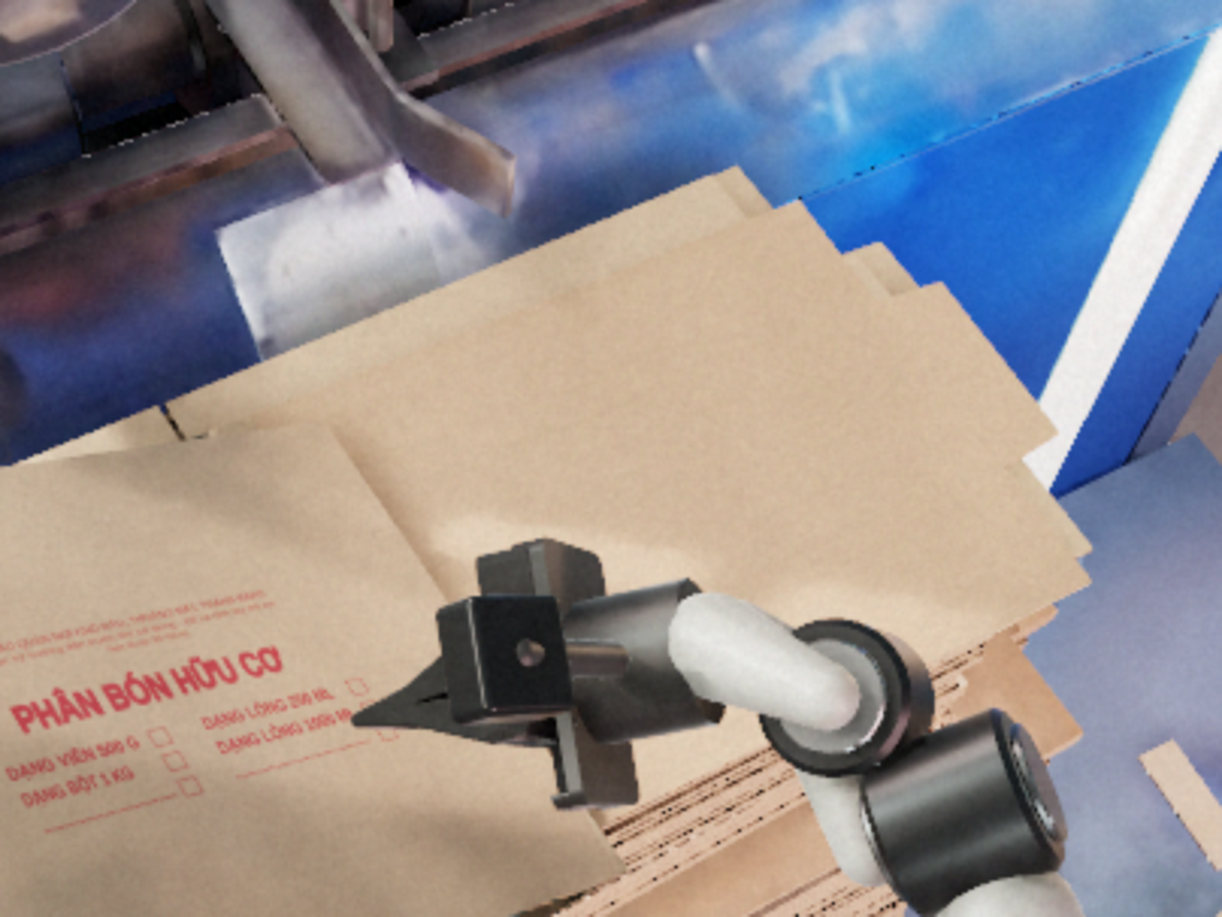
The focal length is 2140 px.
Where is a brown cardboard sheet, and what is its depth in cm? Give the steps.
Position in the image: (352, 355)
Edges: (178, 429), (731, 197)
Size in pixels = √((731 − 178)² + (429 − 197)²) = 600 px
Actual size ≈ 32.1 cm
Distance from the camera = focal length × actual size / size in pixels = 2140 × 32.1 / 600 = 114.5 cm
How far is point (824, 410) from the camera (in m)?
1.084
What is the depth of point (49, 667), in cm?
85.8
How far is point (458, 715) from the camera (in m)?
0.730
